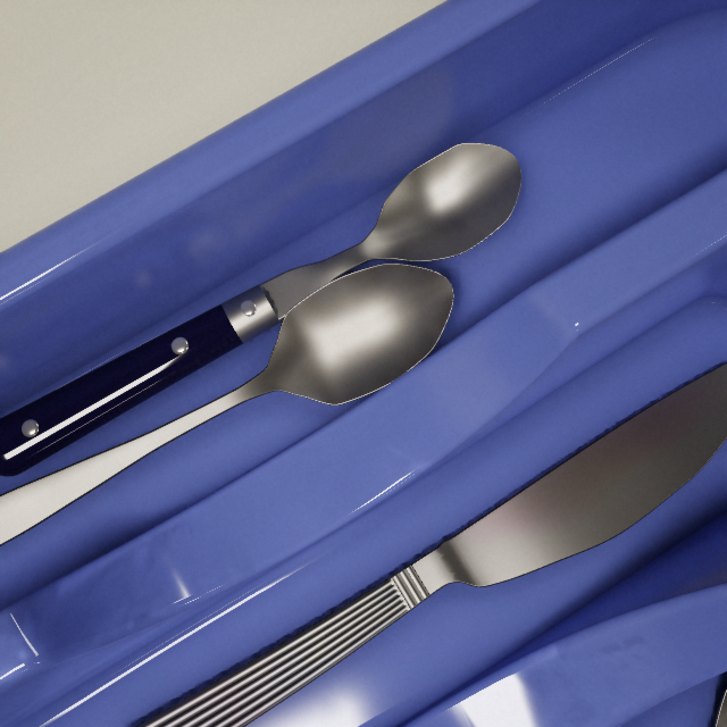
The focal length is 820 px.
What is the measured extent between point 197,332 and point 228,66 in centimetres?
8.1

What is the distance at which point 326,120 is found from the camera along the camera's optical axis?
0.575 feet

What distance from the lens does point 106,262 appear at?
174 millimetres

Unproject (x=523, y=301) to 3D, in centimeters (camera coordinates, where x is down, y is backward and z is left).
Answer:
(-1.3, -16.9, -3.3)

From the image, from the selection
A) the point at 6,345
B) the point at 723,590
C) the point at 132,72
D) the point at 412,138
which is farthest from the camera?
the point at 132,72

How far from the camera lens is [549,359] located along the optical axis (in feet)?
0.556

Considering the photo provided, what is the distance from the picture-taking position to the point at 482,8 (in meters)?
0.178

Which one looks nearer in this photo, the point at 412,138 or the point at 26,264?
the point at 26,264

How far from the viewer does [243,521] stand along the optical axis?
0.632 feet

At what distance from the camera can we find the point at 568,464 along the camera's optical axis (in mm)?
195

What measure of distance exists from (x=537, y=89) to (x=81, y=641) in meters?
0.170

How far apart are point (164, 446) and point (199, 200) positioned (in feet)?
0.212

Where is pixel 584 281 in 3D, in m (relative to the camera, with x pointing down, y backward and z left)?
(-0.017, -0.164, -0.044)

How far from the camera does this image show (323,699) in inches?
7.45

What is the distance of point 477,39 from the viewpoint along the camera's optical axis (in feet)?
0.589

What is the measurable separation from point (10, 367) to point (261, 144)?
0.077 metres

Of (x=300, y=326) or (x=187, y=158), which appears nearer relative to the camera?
(x=187, y=158)
